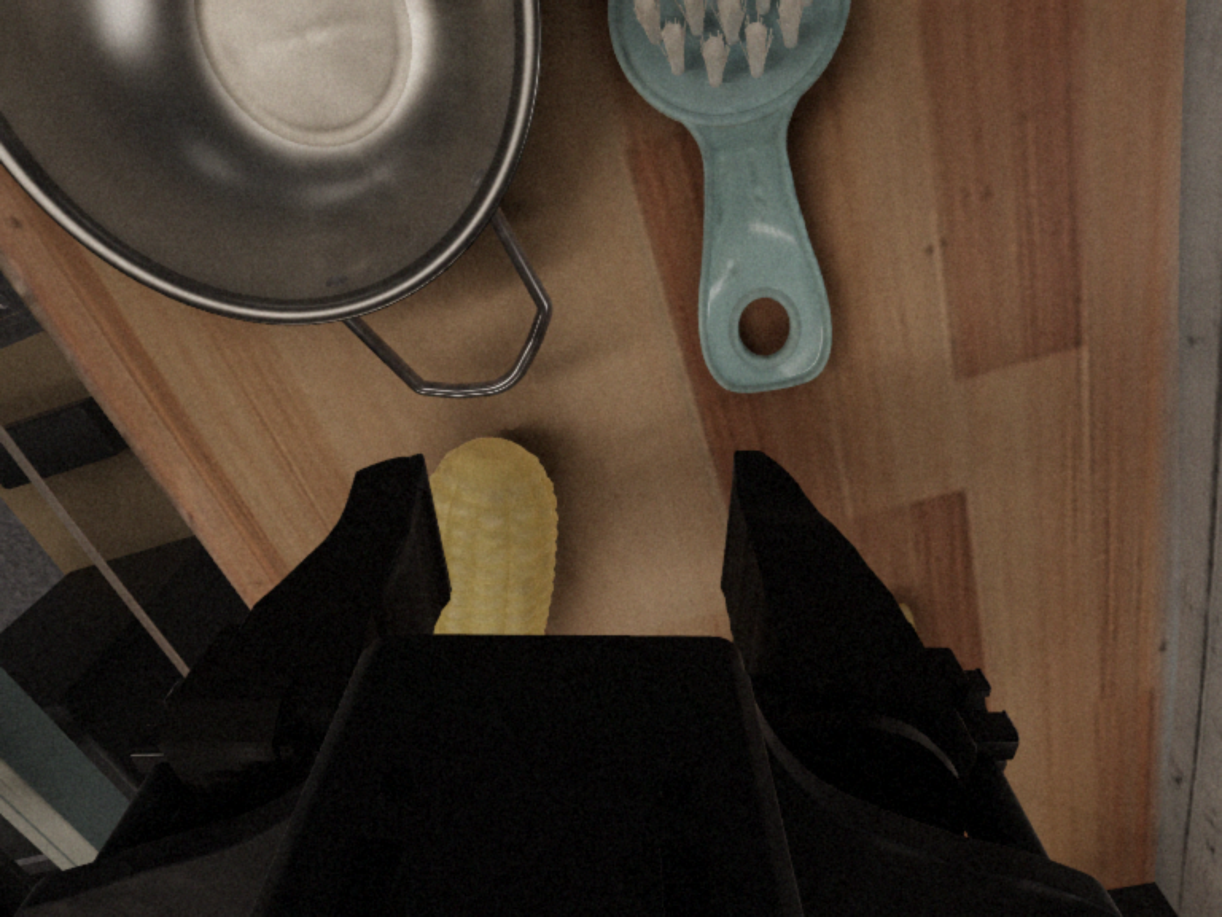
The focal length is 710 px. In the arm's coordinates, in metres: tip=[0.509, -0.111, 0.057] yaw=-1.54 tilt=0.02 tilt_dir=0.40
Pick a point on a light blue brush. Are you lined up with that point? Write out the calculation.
Light blue brush: at (762, 78)
Spot straight below the gripper: (594, 407)
Error right in the image ≈ 0.031 m
Error up in the image ≈ 0.071 m
Image right, in the arm's axes = (cos(yaw), sin(yaw)) = (cos(-1.54), sin(-1.54)) = (0.031, -1.000)
Image up, in the arm's axes = (-sin(yaw), cos(yaw)) = (1.000, 0.031)
Move = error right * image right + error up * image up = 0.031 * (0.031, -1.000) + 0.071 * (1.000, 0.031) = (0.072, -0.029) m
Goal = tip + move = (0.509, -0.111) + (0.072, -0.029) = (0.581, -0.140) m
Distance to move = sqrt(0.072^2 + (-0.029)^2) = 0.078 m
Lined up (within 0.02 m)? 0.078 >= 0.02, so no
